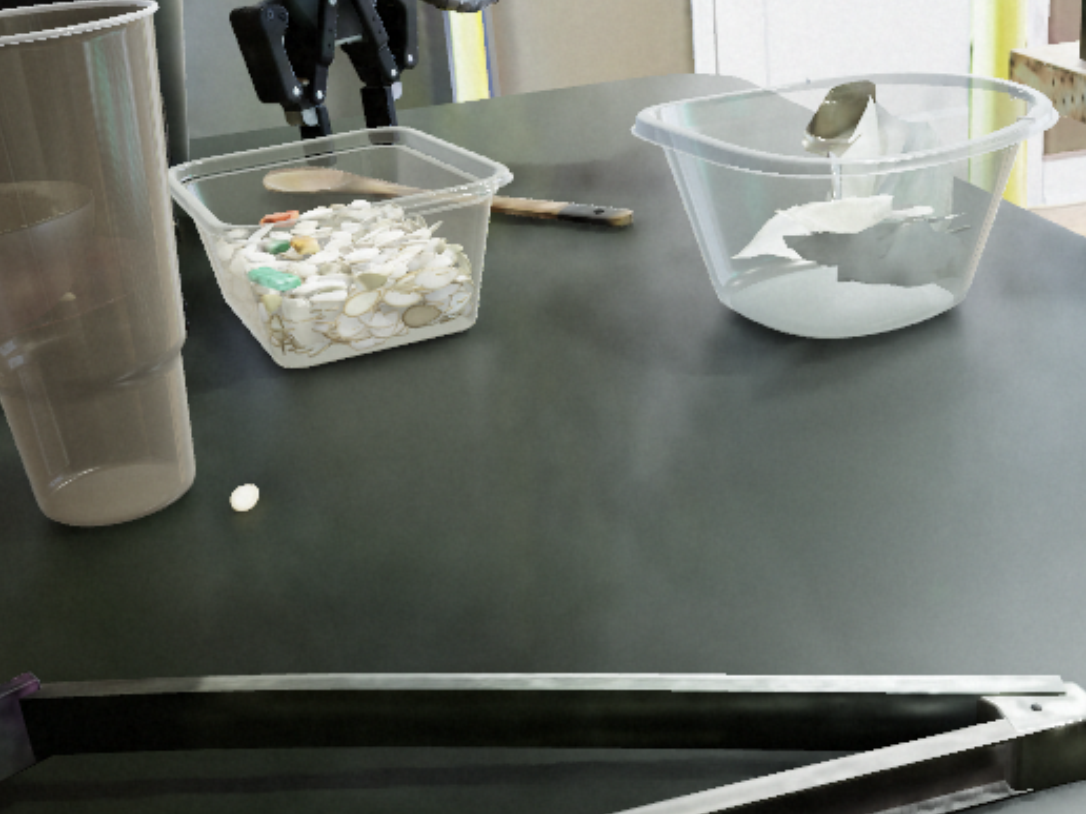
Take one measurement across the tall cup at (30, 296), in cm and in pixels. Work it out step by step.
Real size ≈ 18.3 cm
Edge pixels: (2, 10), (53, 519)
Size in the image = √((53 − 2)² + (519 − 10)²) = 512 px
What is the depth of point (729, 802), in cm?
31.1
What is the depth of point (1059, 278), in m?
0.667
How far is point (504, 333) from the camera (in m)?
0.677
